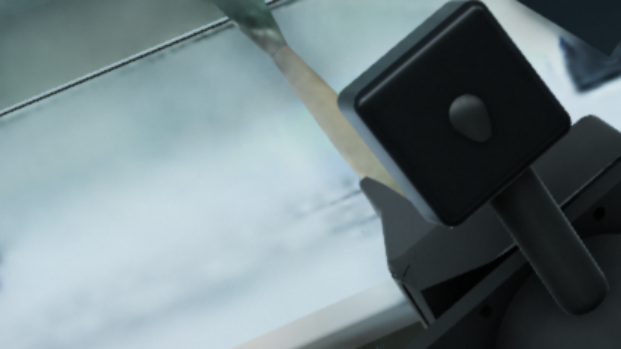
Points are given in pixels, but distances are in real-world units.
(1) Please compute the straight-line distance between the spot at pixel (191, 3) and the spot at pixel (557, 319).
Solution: 20.6 centimeters
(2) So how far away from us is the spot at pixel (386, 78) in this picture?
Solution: 57.4 centimeters
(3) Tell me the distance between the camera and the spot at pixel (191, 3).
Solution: 76.5 centimeters
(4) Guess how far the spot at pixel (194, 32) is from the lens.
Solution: 76.4 centimeters
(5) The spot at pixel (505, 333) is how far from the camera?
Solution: 62.6 centimeters
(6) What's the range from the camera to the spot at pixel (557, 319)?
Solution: 61.2 centimeters
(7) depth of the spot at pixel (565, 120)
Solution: 58.5 centimeters
